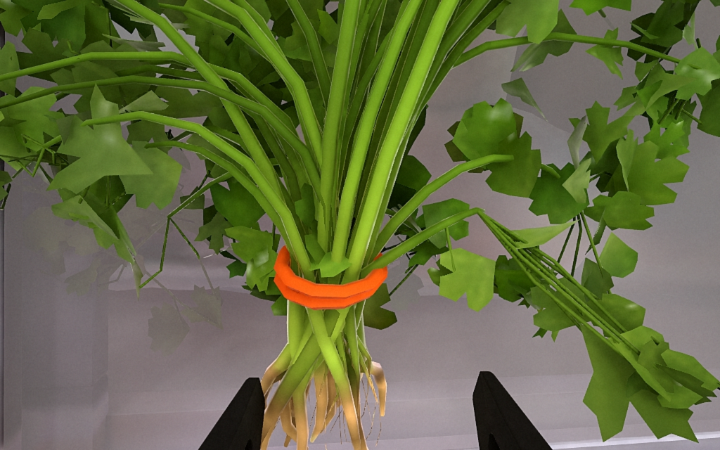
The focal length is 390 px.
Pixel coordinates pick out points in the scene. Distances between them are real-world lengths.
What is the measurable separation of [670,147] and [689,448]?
133 mm

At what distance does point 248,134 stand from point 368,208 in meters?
0.034

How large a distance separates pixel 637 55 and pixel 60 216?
180 millimetres

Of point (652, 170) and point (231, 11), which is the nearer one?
point (231, 11)

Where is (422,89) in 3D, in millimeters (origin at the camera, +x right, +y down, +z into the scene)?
(14, -30, 87)

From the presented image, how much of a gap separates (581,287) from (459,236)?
3.9 centimetres

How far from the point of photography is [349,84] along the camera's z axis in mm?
94

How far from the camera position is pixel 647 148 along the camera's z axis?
11.7 cm

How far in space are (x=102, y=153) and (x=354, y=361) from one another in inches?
3.42

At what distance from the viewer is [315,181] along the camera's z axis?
96mm

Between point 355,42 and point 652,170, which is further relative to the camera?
point 652,170

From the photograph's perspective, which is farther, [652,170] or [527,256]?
[652,170]

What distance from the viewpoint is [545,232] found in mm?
96

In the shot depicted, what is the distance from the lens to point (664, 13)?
4.26 inches

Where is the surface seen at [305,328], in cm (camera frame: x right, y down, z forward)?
(-1.6, 3.0, 11.5)

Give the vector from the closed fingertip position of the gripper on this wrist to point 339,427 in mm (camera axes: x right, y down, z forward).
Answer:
(-10, 26, 27)

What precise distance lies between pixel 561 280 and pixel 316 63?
0.294 feet

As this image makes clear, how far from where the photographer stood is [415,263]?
136mm

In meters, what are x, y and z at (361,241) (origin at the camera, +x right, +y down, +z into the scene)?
(0.000, 0.004, 0.099)

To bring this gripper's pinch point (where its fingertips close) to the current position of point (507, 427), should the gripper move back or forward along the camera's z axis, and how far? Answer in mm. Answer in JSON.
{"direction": "back", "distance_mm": 25}

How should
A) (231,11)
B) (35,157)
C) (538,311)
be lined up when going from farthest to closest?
(538,311), (35,157), (231,11)

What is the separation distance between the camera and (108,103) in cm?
9.5

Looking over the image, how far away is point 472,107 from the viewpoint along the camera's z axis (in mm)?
112

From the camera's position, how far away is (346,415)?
117mm

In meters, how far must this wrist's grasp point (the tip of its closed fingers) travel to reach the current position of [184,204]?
0.081

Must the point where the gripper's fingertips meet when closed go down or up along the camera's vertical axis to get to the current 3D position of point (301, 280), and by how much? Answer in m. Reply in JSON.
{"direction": "up", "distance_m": 0.033}

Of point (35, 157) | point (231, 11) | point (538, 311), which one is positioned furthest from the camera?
point (538, 311)
